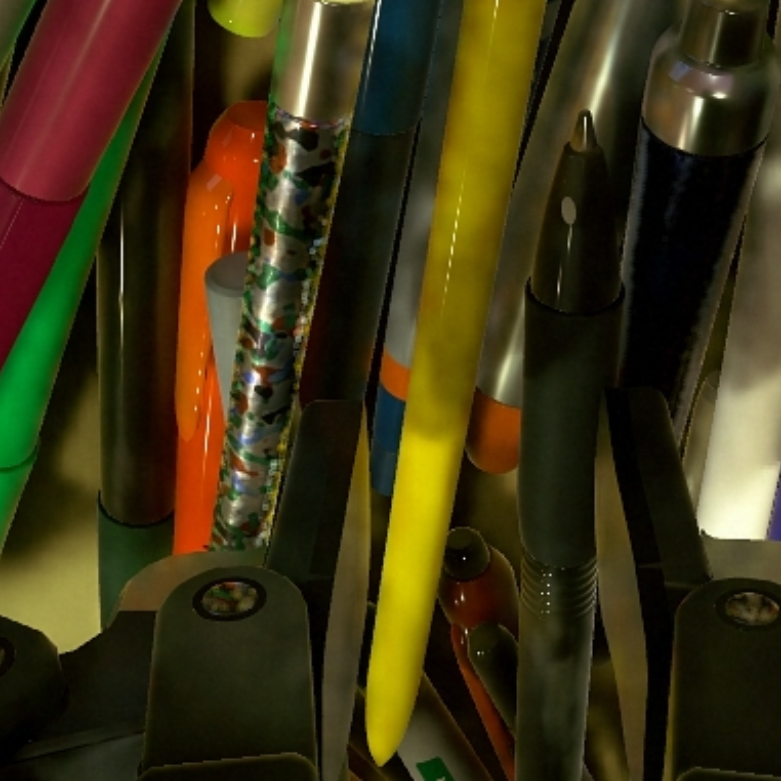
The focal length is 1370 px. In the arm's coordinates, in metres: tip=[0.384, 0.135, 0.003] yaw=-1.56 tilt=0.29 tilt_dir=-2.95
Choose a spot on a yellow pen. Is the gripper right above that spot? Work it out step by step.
Yellow pen: at (437, 423)
Spot straight below the gripper: (468, 306)
Error right in the image ≈ -0.005 m
Error up in the image ≈ -0.001 m
Image right, in the arm's axes = (cos(yaw), sin(yaw)) = (cos(-1.56), sin(-1.56)) = (0.011, -1.000)
Image up, in the arm's axes = (-sin(yaw), cos(yaw)) = (1.000, 0.011)
Move = error right × image right + error up × image up = -0.005 × (0.011, -1.000) + (-0.001) × (1.000, 0.011) = (-0.001, 0.005) m
New position = tip + move = (0.384, 0.135) + (-0.001, 0.005) = (0.383, 0.140) m
Distance to move = √((-0.001)² + 0.005²) = 0.005 m
Lined up (within 0.02 m)? 0.005 < 0.02, so yes
